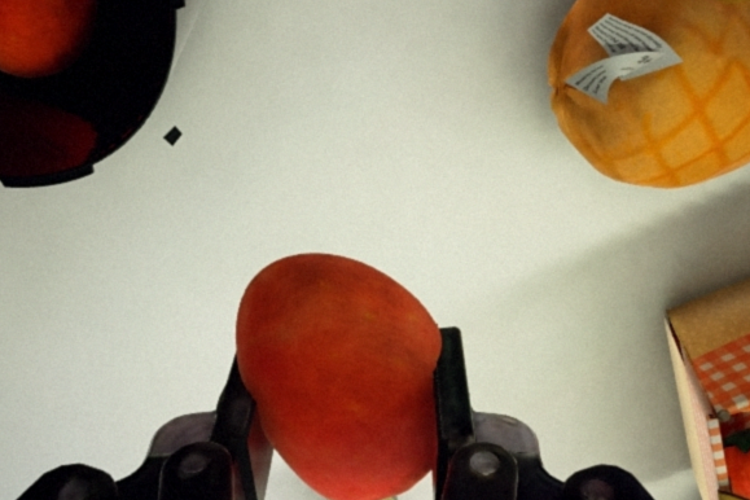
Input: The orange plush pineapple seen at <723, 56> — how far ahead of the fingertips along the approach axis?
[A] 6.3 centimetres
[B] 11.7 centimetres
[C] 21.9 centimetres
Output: B
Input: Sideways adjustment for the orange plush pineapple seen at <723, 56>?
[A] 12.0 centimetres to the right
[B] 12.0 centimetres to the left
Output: A
